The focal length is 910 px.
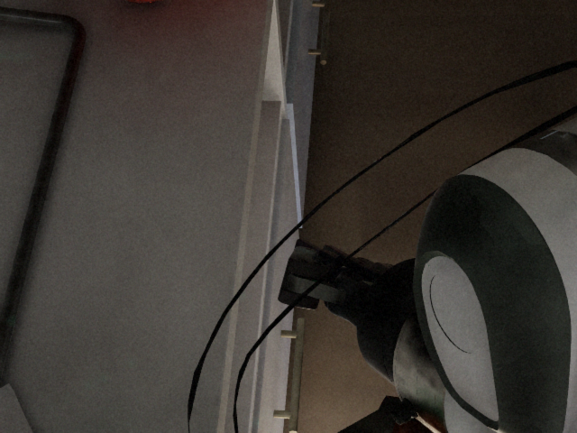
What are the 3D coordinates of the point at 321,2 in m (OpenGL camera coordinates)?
(0.048, 0.312, -1.330)

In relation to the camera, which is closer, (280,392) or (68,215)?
(68,215)

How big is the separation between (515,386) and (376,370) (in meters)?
0.18

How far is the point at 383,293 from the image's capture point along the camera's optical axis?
50.0cm

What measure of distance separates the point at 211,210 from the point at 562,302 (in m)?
0.43

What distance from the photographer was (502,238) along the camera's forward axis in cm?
32.1

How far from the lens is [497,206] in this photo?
326mm

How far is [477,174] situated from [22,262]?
433mm

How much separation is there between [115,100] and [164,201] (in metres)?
0.12

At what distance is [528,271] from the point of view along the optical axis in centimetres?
31.5

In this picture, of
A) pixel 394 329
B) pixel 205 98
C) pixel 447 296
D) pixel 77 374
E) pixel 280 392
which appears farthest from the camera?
pixel 280 392

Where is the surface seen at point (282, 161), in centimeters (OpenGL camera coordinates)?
(-0.7, 6.1, -101.4)

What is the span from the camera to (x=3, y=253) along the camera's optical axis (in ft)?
2.29

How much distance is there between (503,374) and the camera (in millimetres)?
331

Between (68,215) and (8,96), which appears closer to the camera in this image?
(68,215)

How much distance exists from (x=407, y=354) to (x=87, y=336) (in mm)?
286

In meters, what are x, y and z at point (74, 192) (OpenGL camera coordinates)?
(-0.170, 0.019, -0.726)

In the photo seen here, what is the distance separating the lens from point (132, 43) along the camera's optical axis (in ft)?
2.66

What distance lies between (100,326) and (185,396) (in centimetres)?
8.5

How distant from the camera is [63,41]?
81.9 centimetres

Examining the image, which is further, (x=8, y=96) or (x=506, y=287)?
(x=8, y=96)

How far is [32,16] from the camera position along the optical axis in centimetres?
81.3

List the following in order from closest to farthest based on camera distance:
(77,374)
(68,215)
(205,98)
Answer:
(77,374), (68,215), (205,98)
